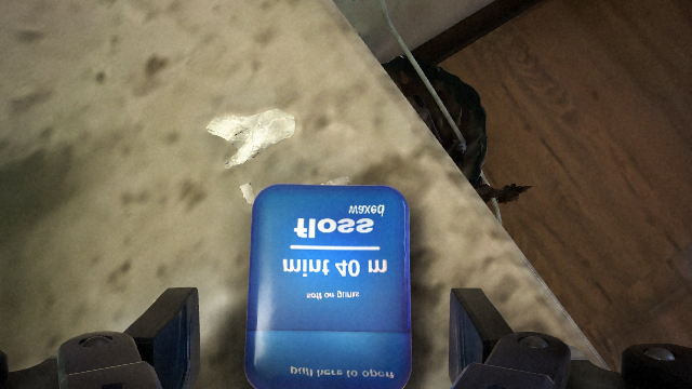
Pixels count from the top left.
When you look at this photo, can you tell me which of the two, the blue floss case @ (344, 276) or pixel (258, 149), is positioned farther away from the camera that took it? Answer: Pixel (258, 149).
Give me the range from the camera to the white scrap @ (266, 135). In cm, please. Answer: Approximately 18.5 cm.
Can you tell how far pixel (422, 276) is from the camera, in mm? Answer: Approximately 176 mm.
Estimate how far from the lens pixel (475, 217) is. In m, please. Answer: Approximately 0.180 m.
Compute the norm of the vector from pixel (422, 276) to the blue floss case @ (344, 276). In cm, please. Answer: Approximately 2.7 cm.
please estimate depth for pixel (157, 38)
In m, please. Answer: Approximately 0.197 m.
